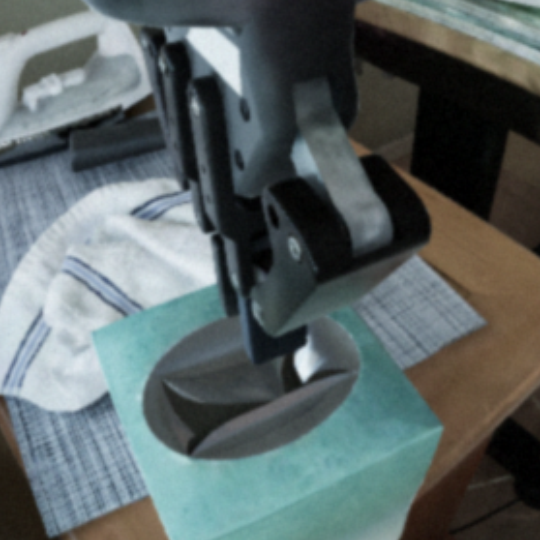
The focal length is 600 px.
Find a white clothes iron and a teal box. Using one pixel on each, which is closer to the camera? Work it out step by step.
White clothes iron: at (14, 126), depth ≈ 54.2 cm
Teal box: at (250, 475), depth ≈ 20.5 cm
Depths: 20.5 < 54.2
Answer: teal box
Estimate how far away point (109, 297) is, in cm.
39.9
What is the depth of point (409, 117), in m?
1.64
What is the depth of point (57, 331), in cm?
36.1
